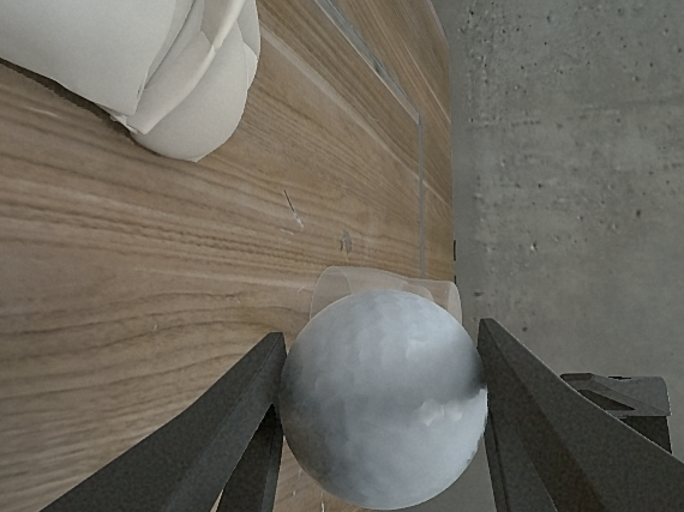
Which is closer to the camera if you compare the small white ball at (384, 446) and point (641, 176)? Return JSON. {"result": "small white ball at (384, 446)"}
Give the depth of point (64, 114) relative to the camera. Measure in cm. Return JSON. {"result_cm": 22.2}
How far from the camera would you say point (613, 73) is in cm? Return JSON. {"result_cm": 87.0}
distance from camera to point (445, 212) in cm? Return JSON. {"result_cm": 89.5}
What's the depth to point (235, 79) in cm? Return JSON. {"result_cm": 24.4}
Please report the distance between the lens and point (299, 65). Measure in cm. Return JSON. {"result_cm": 41.4}
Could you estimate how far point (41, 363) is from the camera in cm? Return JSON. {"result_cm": 21.2}
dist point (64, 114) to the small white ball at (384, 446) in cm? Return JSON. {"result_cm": 20.3}
